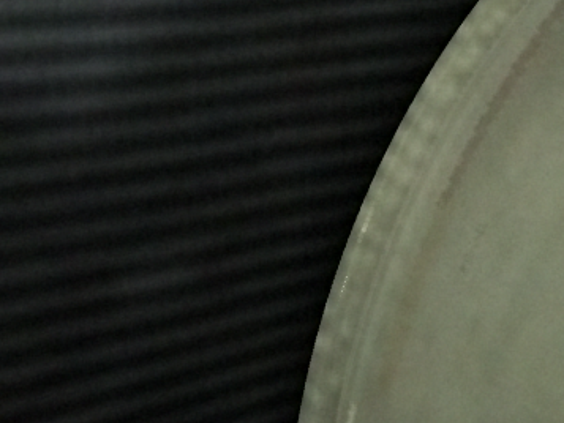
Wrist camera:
**Question:** Range to the spot at pixel (398, 237)?
Options: 0.4 inches | 3.9 inches | 1.8 inches | 0.8 inches
**Answer:** 3.9 inches

**Question:** Range to the spot at pixel (338, 179)?
Options: 4.2 inches | 6.7 inches
**Answer:** 4.2 inches

**Question:** Range to the spot at pixel (520, 384)?
Options: 4.9 inches | 3.3 inches
**Answer:** 4.9 inches

